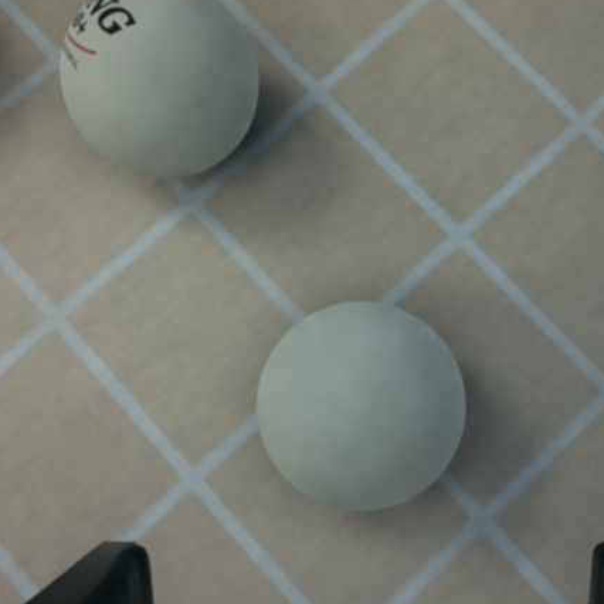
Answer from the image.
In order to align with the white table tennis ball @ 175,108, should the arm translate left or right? Left.
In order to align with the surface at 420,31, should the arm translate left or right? Right.
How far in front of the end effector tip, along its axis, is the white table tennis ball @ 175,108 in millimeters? Approx. 70 millimetres.
